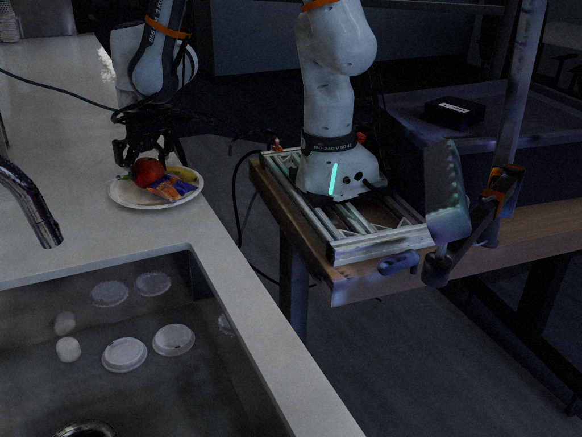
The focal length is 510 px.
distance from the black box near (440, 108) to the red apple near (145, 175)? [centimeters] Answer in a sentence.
The segment joining the black box near (440, 108) and the red apple near (145, 175) has a length of 71.0 centimetres.

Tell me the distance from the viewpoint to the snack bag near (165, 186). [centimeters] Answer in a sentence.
The range from the camera to the snack bag near (165, 186) is 118.0 centimetres.

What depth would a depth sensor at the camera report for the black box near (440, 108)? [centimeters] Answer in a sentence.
The camera sees the black box near (440, 108) at a depth of 119.0 centimetres.

